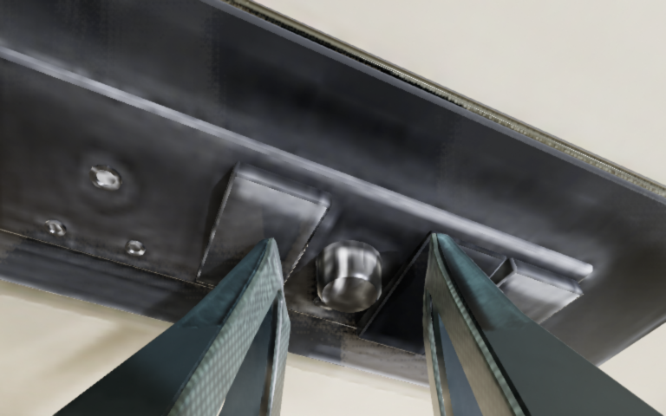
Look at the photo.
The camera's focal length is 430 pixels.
<question>Relative to the camera, is the point at (2, 291) nearer than the point at (21, 87)? (yes/no)</question>
<answer>no</answer>
<question>Tell me the distance from the viewpoint to the point at (501, 146). (Unit: millimeters) Don't use digits.</question>
<answer>ninety-three millimetres</answer>
<question>Compute the depth of the point at (333, 121) in camera coordinates. (Unit: millimeters) Don't use digits.</question>
<answer>ninety millimetres</answer>
<question>Camera-to-point at (658, 350) range, in millimeters? Don't use digits.</question>
<answer>one hundred fifty-five millimetres</answer>
<question>Are the camera and the point at (270, 363) less than 200 millimetres apart? (yes/no)</question>
<answer>yes</answer>
<question>Could you estimate how far the point at (216, 112) is from the camera, in millimeters? Don't use digits.</question>
<answer>eighty-nine millimetres</answer>
